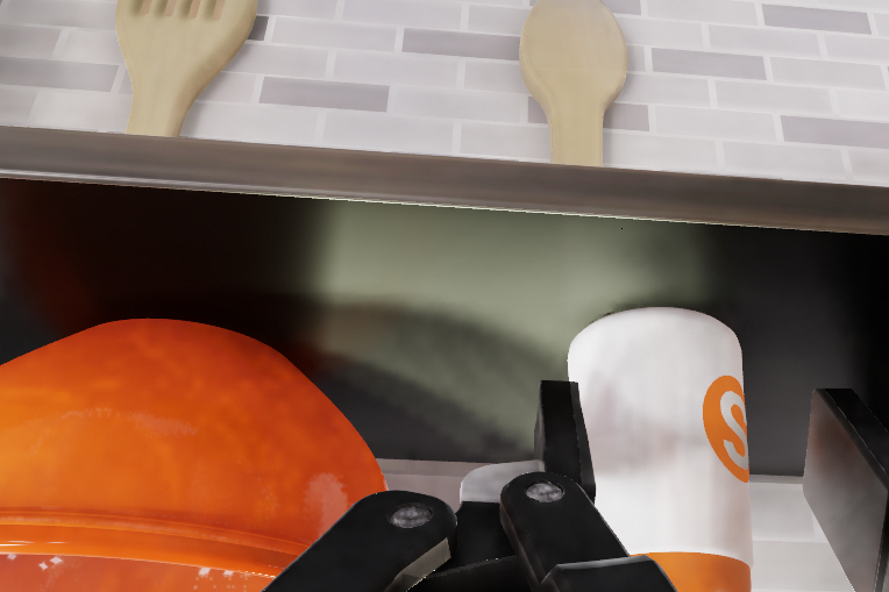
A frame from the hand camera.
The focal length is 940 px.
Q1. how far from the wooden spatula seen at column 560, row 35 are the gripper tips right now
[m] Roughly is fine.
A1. 0.20 meters

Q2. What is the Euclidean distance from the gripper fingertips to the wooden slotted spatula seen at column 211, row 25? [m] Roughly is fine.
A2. 0.23 meters

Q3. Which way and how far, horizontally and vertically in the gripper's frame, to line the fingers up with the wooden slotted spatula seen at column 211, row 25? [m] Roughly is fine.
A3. 0.14 meters left, 0.07 meters up

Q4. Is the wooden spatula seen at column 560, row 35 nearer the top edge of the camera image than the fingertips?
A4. yes

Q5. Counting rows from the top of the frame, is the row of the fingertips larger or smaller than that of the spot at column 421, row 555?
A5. smaller

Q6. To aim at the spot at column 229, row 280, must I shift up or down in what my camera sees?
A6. up

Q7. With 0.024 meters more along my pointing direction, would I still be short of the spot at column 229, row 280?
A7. no

